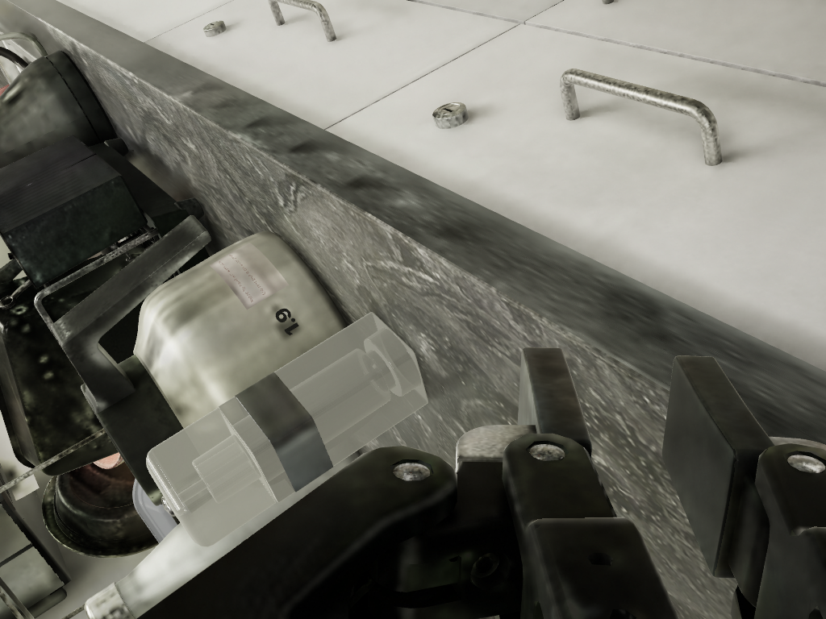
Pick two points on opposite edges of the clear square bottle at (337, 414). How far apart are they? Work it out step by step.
Actual span ≈ 6.3 cm
Edge pixels: (301, 355), (358, 448)
Span in the image = √((358 - 301)² + (448 - 355)²) = 109 px
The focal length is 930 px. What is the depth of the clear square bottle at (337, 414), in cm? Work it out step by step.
Depth = focal length · actual span / span in the image = 930 · 6.3 / 109 = 53.8 cm
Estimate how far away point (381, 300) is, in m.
0.525
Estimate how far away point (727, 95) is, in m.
0.476
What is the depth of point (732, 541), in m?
0.137
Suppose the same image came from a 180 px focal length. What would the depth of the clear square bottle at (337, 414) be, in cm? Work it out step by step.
Depth = focal length · actual span / span in the image = 180 · 6.3 / 109 = 10.4 cm
